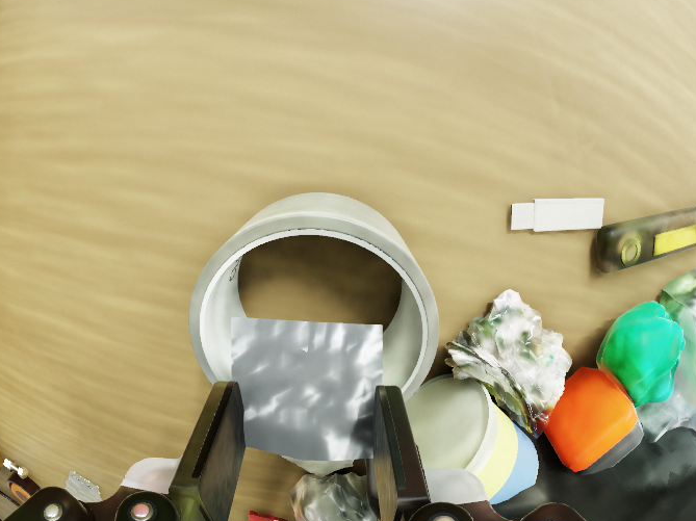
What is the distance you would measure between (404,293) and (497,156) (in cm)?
7.4

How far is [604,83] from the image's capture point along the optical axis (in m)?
0.14

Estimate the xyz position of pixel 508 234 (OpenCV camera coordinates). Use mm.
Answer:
(75, -12, 160)

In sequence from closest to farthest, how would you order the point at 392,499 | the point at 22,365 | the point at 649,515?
the point at 392,499 → the point at 649,515 → the point at 22,365

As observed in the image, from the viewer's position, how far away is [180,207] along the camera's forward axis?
0.496 feet

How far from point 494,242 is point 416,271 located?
68 mm

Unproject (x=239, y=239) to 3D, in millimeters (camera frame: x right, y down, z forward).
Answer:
(-33, -6, 108)

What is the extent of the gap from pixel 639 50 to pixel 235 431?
0.24 meters

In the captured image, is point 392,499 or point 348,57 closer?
point 392,499

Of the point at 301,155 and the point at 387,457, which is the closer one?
the point at 387,457

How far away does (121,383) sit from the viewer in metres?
0.18

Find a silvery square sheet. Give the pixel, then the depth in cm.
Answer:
[313,394], 9.6 cm

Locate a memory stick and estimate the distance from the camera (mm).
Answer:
(546, 214), 154 mm

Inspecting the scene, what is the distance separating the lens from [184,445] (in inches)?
7.88

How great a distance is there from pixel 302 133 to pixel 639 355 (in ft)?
0.64

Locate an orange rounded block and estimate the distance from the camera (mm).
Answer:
[594,440], 144 mm

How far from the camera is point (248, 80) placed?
135 mm

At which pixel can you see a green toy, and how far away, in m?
(647,373), 0.142 m

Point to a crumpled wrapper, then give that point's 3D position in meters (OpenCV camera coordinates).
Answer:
(522, 364), at (0.082, 0.048, 0.153)

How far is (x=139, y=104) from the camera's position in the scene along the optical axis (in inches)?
5.31

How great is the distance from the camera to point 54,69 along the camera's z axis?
12.4cm

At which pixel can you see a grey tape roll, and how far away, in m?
[215,314], 0.131 m

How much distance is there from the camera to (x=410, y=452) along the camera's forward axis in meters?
0.07
